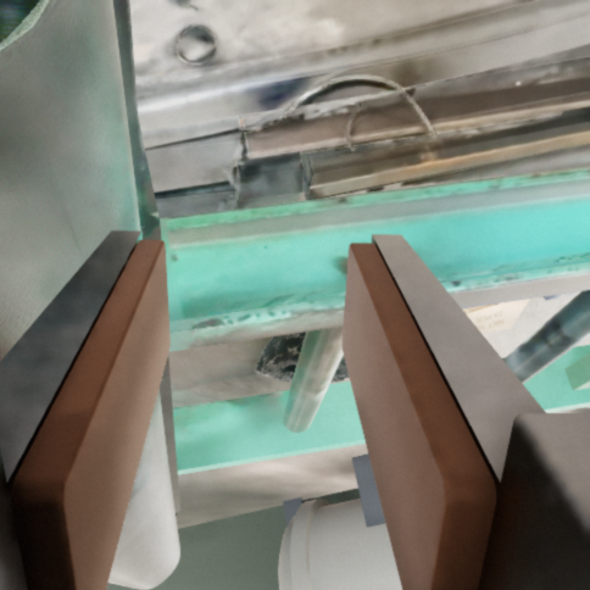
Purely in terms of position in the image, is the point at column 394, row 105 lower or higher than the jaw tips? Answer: higher
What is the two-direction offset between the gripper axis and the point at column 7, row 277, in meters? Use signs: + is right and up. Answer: (-0.045, -0.010)
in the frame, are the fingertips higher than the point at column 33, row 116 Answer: no
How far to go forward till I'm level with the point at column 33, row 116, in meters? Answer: 0.023
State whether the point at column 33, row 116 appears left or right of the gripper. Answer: left
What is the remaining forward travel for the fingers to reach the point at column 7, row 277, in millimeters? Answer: 32
